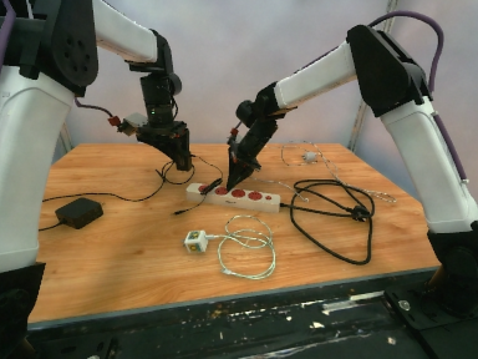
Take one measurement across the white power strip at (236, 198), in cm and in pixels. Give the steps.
True size: about 25.5 cm
Edges: (186, 191), (283, 205)
Size in pixels = sqrt((283 - 186)^2 + (205 - 191)^2) = 98 px
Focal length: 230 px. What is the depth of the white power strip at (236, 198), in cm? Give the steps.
Distance = focal length * true size / size in pixels = 230 * 25.5 / 98 = 59.8 cm
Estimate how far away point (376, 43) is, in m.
0.307
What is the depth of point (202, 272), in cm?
41.5
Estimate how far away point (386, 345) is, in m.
0.325
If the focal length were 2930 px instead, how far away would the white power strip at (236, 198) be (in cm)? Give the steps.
Distance = focal length * true size / size in pixels = 2930 * 25.5 / 98 = 762.4 cm
